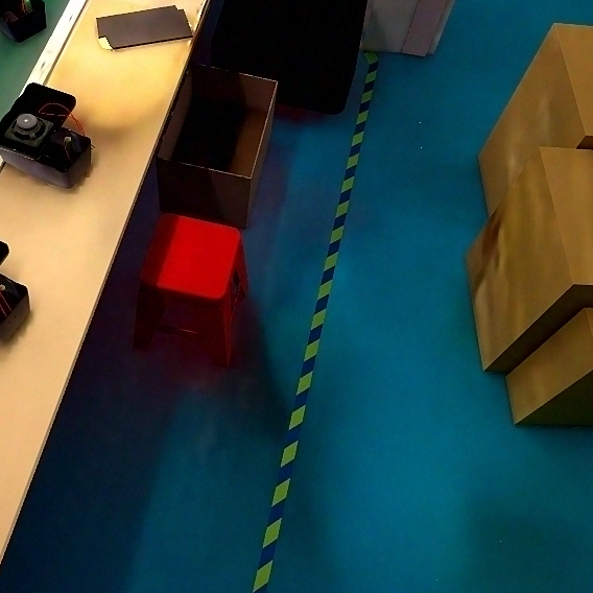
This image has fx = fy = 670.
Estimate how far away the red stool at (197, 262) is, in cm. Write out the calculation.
True size ≈ 40.8 cm
Edges: (181, 336), (207, 221)
Apparent size = √((207 − 181)² + (336 − 221)²) = 118 px
Depth = focal length × true size / apparent size = 670 × 40.8 / 118 = 231.7 cm
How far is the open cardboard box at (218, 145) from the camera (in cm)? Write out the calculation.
True size ≈ 41.9 cm
Edges: (164, 133), (264, 156)
Apparent size = √((264 − 164)² + (156 − 133)²) = 103 px
Depth = focal length × true size / apparent size = 670 × 41.9 / 103 = 272.6 cm
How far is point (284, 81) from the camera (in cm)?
284.1
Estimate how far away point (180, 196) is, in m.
2.634
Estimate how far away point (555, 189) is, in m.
2.101
